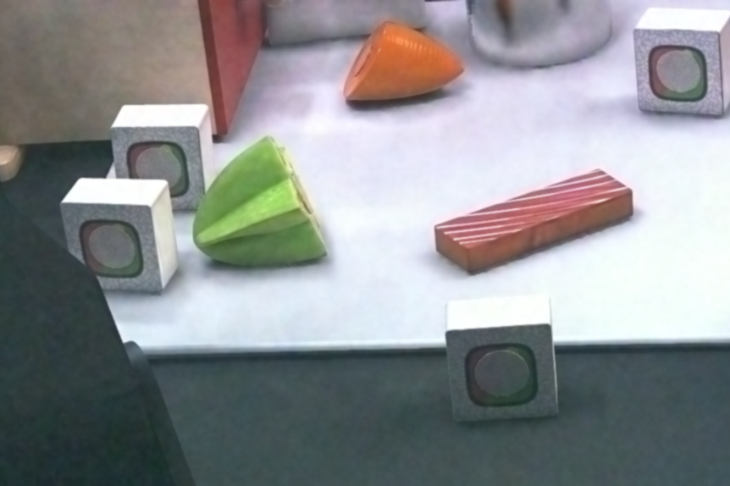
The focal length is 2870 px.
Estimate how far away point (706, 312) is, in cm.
103.7
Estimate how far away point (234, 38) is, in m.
1.222
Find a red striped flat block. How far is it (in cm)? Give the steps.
Pixel: (462, 240)
Opposite edges: (440, 253), (628, 188)
Apparent size = √((628 − 440)² + (253 − 188)²) = 199 px
True size ≈ 7.8 cm
Distance from the camera = focal length × true size / apparent size = 2870 × 7.8 / 199 = 112.5 cm
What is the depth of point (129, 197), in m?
1.081
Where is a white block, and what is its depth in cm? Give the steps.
Pixel: (691, 42)
Opposite edges: (685, 9), (685, 113)
Apparent size = 113 − 9 = 104 px
True size ≈ 4.2 cm
Distance from the camera = focal length × true size / apparent size = 2870 × 4.2 / 104 = 115.9 cm
